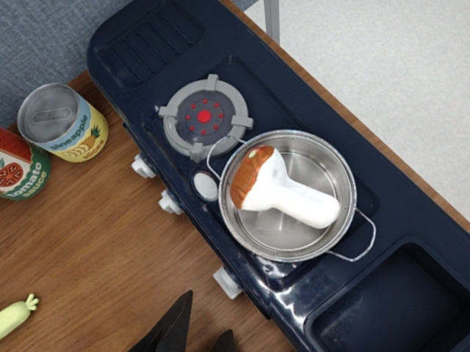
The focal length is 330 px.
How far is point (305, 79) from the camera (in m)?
0.351
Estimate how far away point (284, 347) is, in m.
0.281
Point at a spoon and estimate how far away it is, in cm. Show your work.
Location: (12, 320)
Endpoints: (8, 306), (21, 322)
Size in the image = sqrt((21 - 8)^2 + (322 - 306)^2) = 21 px
Physical size ≈ 2.0 cm
Depth = focal length * physical size / size in the image = 330 * 2.0 / 21 = 31.4 cm
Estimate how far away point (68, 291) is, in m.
0.323
